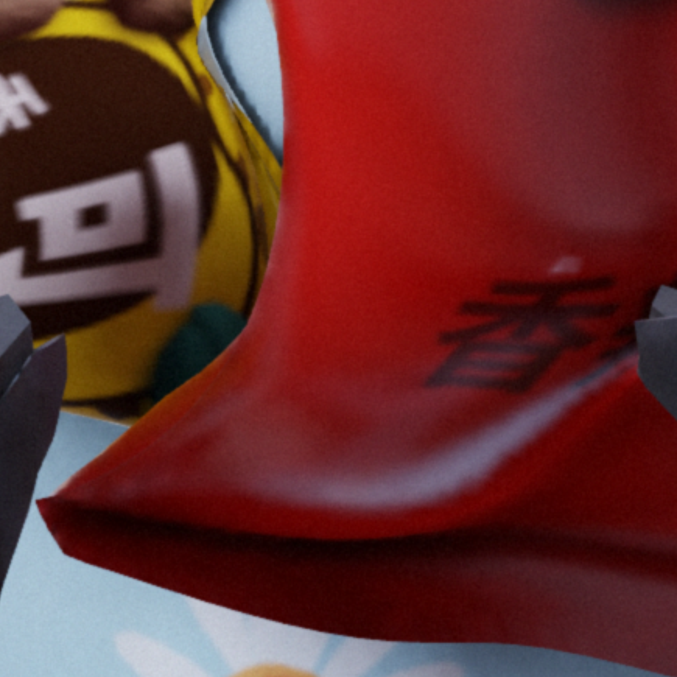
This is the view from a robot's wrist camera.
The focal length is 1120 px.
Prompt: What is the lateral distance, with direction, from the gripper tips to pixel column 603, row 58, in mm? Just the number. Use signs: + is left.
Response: -22

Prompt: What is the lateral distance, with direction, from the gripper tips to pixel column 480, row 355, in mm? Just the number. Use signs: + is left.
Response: -12

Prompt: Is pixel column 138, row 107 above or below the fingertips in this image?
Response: Above

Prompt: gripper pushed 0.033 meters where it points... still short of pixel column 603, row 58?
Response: No

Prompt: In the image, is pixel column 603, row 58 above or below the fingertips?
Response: Above

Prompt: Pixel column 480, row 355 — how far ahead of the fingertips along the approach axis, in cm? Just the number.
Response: 0.6

